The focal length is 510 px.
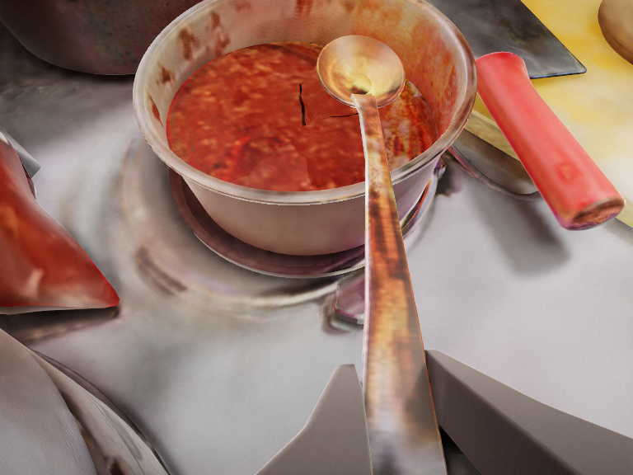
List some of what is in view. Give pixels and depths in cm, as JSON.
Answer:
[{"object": "long-handled metal spoon", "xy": [387, 300], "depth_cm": 9.5}]

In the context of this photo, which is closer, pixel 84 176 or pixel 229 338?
pixel 229 338

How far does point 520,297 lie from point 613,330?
0.160ft

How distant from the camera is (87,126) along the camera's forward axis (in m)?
0.352

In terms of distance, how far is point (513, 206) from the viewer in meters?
0.313

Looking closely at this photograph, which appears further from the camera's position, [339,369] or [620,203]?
[620,203]

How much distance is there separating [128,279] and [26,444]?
0.555 ft

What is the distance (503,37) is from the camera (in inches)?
14.15

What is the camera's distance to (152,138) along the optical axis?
0.793ft

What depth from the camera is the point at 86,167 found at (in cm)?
33.3

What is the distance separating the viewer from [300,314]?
276 mm

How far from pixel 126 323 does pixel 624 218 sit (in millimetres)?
292

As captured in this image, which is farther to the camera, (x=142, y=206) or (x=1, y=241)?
(x=142, y=206)

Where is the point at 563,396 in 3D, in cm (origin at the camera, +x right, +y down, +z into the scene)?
(12.2, 7.8, 25.1)

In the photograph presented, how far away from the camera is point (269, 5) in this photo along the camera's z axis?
12.66 inches

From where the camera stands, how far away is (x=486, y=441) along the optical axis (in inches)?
2.40

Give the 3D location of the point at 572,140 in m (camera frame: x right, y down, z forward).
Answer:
(0.144, -0.055, 0.287)

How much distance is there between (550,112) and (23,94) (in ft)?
1.174
